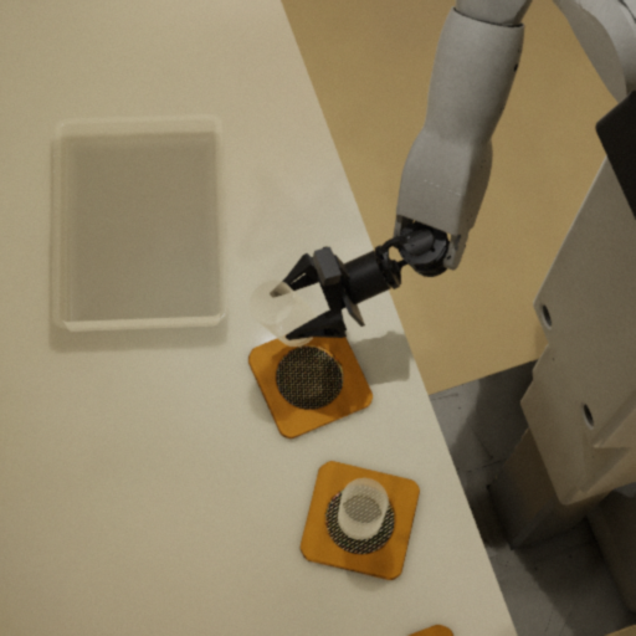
Operator: 9.9 feet — is the clear glass at (x=275, y=309) closer than that to the camera?
Robot: Yes
Operator: 11 feet — is the wooden coaster at (x=304, y=391) closer than that to the camera?
Robot: Yes
Operator: 2 feet — is the surface at (x=625, y=260) closer than that to the camera?
Robot: No
Operator: 10 feet — is the clear plastic tray at (x=106, y=227) closer than that to the camera?
Robot: Yes
Operator: 10 feet — is the surface at (x=585, y=473) closer than that to the camera?
Robot: Yes
Operator: 4 feet — is the surface at (x=529, y=598) closer than that to the camera?
Robot: No
